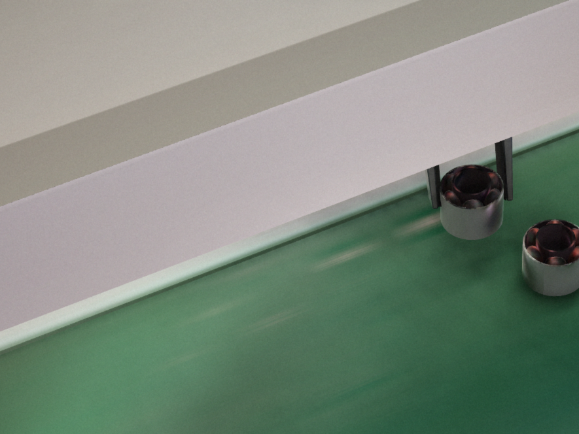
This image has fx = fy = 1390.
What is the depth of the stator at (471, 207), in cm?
100.1
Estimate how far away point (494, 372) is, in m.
0.94
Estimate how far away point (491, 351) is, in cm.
95.3
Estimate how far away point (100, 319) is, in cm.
100.4
